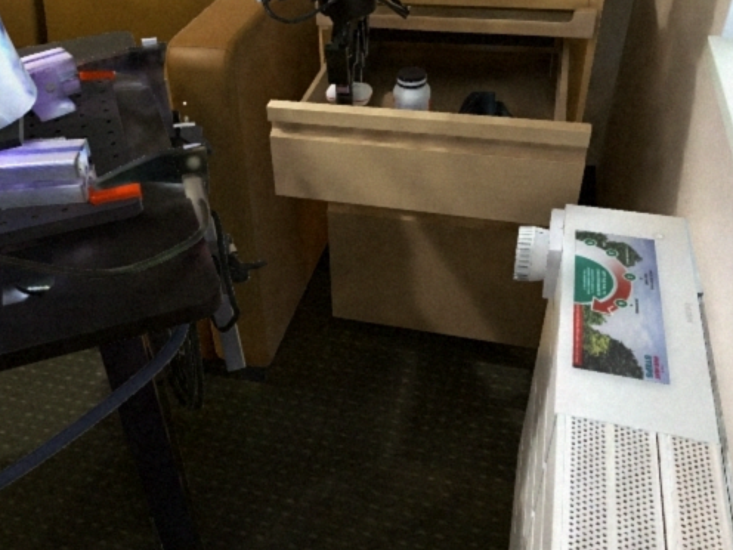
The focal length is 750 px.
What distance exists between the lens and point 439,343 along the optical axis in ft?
5.039

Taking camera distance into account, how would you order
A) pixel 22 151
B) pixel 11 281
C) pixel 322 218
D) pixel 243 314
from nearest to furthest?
1. pixel 11 281
2. pixel 22 151
3. pixel 243 314
4. pixel 322 218

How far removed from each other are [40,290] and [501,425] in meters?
0.999

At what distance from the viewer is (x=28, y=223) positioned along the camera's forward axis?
23.31 inches

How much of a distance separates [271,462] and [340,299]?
1.067ft

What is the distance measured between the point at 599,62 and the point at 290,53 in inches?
29.67

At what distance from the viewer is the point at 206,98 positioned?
1.033 metres

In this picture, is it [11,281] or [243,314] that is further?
[243,314]

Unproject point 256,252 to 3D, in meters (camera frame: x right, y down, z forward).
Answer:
(-0.182, -0.038, 1.221)

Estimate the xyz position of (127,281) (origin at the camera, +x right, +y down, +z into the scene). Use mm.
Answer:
(-181, 5, 553)

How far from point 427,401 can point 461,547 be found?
290 mm

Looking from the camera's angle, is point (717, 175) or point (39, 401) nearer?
point (717, 175)

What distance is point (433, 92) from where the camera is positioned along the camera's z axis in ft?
3.881

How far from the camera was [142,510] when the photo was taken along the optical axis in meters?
1.243

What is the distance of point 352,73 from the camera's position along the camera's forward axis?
960 millimetres

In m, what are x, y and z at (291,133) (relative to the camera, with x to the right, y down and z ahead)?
(-0.097, -0.182, 0.949)

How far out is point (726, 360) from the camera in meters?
0.646

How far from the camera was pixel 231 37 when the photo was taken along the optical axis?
101.6 centimetres

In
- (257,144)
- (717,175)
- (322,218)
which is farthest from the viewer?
(322,218)

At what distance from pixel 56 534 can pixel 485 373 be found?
0.815 m

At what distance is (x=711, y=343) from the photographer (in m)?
0.695

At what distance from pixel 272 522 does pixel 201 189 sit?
29.78 inches

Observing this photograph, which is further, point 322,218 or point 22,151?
point 322,218
